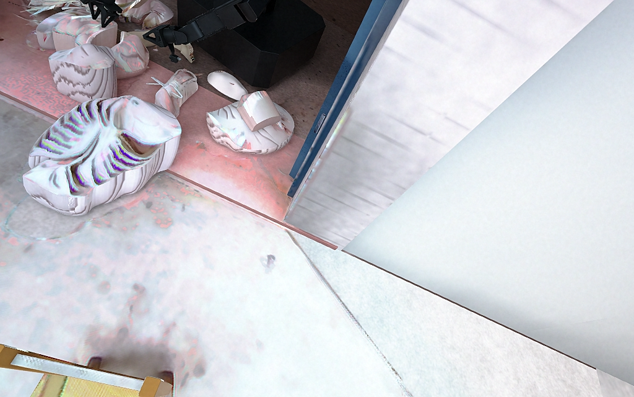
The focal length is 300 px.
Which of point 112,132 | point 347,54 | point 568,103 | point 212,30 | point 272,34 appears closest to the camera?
point 568,103

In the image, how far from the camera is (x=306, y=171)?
1.195 meters

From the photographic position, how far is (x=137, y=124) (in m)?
1.075

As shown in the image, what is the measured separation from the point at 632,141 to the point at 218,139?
51.24 inches

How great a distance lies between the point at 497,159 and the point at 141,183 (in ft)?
3.769

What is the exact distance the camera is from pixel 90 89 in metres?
1.155

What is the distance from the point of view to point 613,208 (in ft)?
2.606

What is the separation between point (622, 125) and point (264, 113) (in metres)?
1.134

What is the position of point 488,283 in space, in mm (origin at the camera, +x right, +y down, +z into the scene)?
(689, 340, 1228)

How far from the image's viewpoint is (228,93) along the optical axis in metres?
1.507

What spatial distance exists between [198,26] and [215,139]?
1.466 feet

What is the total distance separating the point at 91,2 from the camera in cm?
115.2

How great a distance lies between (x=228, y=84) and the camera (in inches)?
58.67

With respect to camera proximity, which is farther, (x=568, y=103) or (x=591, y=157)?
(x=591, y=157)

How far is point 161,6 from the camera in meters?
1.470

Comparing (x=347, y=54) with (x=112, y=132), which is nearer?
(x=347, y=54)

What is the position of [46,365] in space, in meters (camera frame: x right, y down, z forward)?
(-0.401, 0.246, 0.452)

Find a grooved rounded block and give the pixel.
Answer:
(86, 80)
